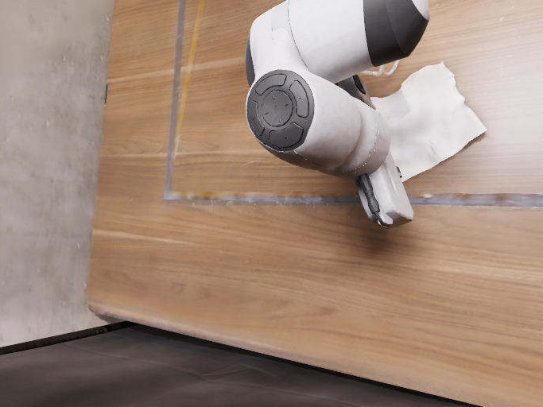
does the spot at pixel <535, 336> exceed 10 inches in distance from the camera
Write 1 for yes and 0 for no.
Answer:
1
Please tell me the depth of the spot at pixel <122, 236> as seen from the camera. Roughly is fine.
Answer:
Around 41 inches.
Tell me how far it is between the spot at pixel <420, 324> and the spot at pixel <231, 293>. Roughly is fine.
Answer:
Around 13 inches.
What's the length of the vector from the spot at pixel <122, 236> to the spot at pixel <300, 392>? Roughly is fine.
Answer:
Around 21 inches.
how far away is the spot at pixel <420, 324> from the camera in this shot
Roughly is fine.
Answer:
Around 28 inches.
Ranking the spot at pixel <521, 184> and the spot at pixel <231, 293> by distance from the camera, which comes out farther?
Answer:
The spot at pixel <231, 293>.
